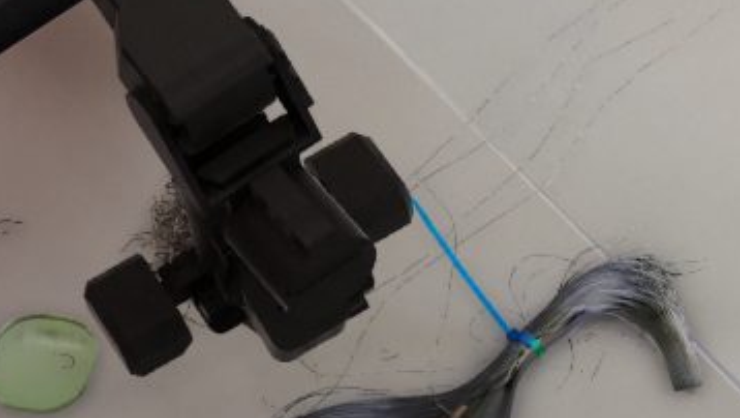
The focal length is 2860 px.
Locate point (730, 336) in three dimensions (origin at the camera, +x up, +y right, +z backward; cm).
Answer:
(-7.5, 21.4, -169.0)

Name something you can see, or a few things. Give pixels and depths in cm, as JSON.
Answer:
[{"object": "green shallow dish", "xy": [17, 379], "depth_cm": 172.3}]

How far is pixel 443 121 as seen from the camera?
179.4cm

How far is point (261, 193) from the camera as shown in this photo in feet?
4.843

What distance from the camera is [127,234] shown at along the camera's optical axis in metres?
1.775

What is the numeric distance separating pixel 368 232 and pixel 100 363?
21.1 cm

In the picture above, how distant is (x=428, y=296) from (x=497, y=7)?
227 millimetres

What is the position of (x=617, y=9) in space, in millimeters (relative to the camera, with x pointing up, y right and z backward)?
(128, 159, -1835)

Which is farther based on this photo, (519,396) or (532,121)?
(532,121)

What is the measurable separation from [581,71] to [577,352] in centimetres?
20.6

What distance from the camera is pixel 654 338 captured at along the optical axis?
1.679m

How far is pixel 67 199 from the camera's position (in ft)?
5.892

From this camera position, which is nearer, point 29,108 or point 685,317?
point 685,317

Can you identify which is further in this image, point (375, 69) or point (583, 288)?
point (375, 69)

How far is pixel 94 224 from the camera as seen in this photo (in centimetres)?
178.3

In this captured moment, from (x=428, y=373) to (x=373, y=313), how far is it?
5.5 cm

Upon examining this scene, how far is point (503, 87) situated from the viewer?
1.812m

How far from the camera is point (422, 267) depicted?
173.5cm
